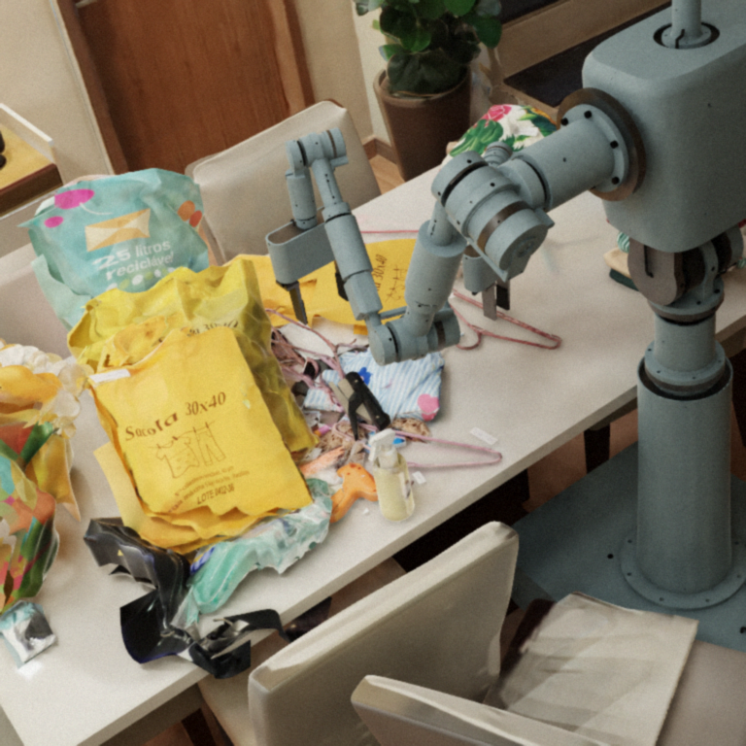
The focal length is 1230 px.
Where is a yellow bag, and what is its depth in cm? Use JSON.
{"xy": [173, 439], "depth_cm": 204.4}
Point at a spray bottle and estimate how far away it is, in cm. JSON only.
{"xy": [392, 482], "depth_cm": 202.7}
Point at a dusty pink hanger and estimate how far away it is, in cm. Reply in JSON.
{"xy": [532, 344], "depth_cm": 238.3}
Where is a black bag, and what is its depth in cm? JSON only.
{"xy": [168, 579], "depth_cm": 194.5}
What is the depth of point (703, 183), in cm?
178.1
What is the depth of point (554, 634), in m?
2.261
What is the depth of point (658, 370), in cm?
210.7
